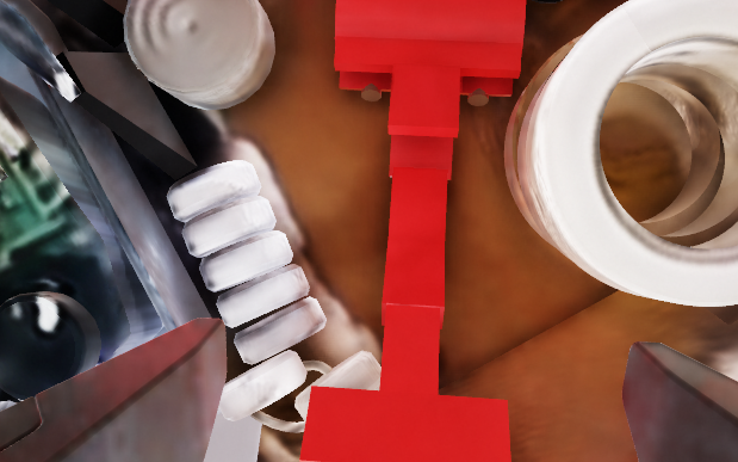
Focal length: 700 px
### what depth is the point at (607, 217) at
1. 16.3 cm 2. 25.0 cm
1

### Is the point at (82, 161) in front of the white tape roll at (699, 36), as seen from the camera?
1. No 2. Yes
1

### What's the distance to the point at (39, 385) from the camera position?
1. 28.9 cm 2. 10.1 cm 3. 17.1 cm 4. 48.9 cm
3

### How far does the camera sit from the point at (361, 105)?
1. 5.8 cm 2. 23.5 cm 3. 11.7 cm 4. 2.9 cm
2

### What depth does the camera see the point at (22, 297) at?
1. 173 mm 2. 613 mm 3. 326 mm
1

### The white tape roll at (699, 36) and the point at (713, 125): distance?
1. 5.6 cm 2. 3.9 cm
1

